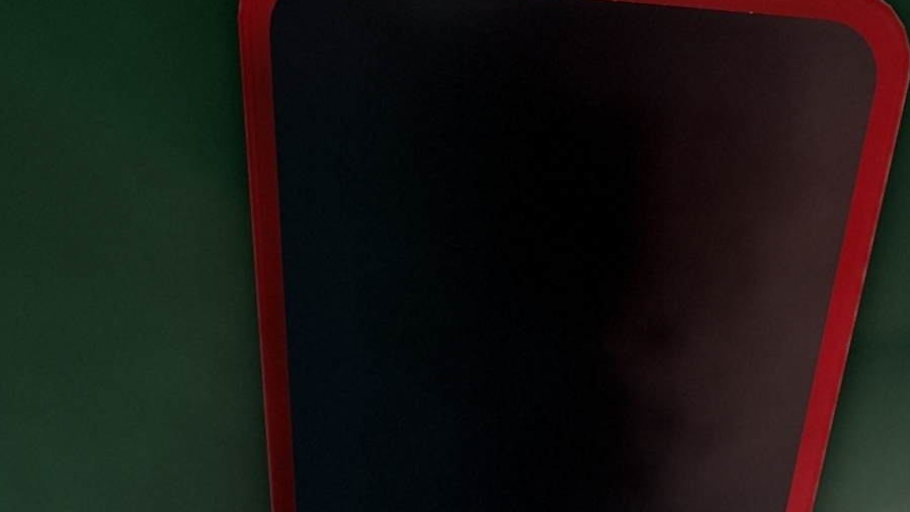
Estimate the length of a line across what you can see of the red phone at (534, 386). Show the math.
True span ≈ 8.2 cm
Opposite edges: (263, 386), (839, 386)
Span in pixels = 839 - 263 = 576 px
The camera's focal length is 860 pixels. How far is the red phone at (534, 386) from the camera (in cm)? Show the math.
Distance from the camera = focal length × true span / span in pixels = 860 × 8.2 / 576 = 12.2 cm
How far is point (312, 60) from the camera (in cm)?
10.6
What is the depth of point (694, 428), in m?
0.124
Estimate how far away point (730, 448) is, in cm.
12.5
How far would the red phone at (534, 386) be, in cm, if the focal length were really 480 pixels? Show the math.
Distance from the camera = focal length × true span / span in pixels = 480 × 8.2 / 576 = 6.8 cm
